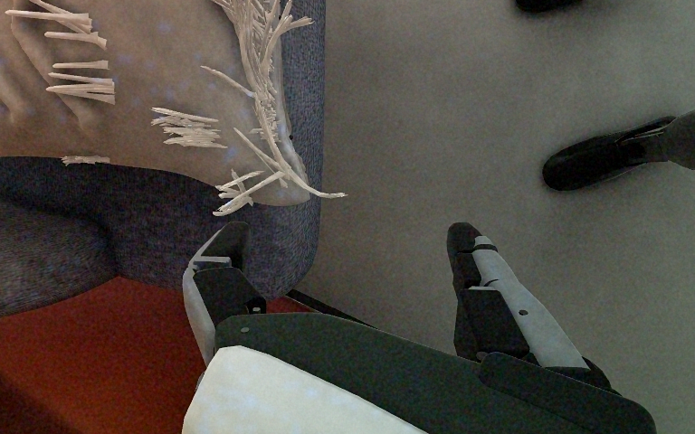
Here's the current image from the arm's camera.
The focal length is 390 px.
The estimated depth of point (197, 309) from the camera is 113 mm.
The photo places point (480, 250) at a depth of 153 mm.
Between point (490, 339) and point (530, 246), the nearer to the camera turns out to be point (490, 339).
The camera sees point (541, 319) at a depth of 107 mm.
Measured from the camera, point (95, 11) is 220 mm away.
